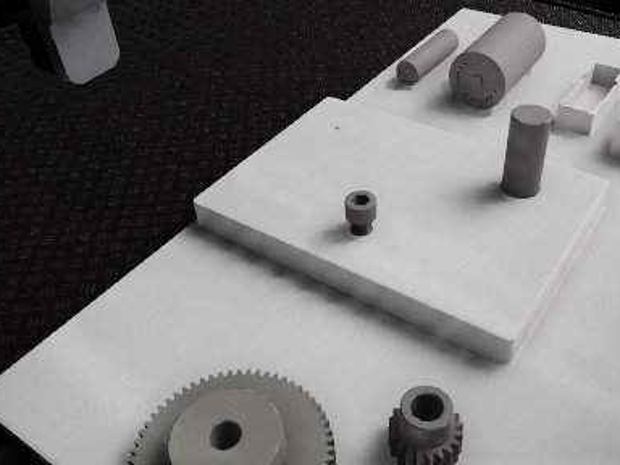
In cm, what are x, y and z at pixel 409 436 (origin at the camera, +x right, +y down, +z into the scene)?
(2.9, 6.1, 19.1)

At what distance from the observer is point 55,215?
1.057 feet

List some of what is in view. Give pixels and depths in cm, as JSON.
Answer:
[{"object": "small grey fastener", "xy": [362, 201], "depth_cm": 25.9}, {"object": "thick grey cylinder", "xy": [506, 47], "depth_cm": 33.9}, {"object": "narrow grey cylinder", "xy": [438, 49], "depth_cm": 38.1}, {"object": "grey peg", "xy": [533, 121], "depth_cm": 24.8}, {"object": "small grey gear", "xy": [420, 431], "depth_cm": 18.6}]

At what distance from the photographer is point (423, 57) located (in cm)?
37.2

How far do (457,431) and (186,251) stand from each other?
0.143 m

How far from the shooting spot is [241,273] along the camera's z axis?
0.270 meters

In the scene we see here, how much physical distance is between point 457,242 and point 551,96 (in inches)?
5.95

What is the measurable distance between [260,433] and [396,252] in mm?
93

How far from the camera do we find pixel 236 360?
23.6 centimetres

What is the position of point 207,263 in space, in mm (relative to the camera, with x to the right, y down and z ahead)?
(-43, 13, 277)

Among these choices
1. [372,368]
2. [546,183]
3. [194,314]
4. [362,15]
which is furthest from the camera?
[362,15]

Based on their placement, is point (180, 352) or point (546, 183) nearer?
point (180, 352)

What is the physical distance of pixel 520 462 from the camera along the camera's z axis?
0.196 metres

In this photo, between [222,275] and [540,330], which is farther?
[222,275]

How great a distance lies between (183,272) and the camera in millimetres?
274

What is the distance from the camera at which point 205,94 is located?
1.322 ft

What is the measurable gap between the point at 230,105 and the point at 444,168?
0.507 feet

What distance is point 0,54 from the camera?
47.0 cm
